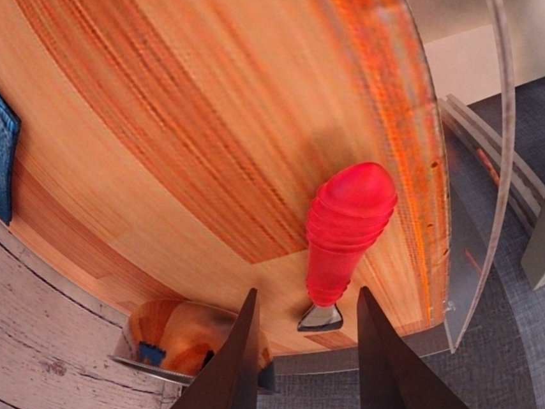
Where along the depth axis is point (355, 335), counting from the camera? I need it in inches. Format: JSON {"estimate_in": 7.1}
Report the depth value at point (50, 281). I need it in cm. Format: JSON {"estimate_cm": 14.0}
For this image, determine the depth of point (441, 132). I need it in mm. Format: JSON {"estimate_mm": 54}
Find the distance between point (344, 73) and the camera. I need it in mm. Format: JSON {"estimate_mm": 48}
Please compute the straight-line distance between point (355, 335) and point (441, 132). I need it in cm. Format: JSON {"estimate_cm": 18.0}
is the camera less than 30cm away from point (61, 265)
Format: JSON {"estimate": true}
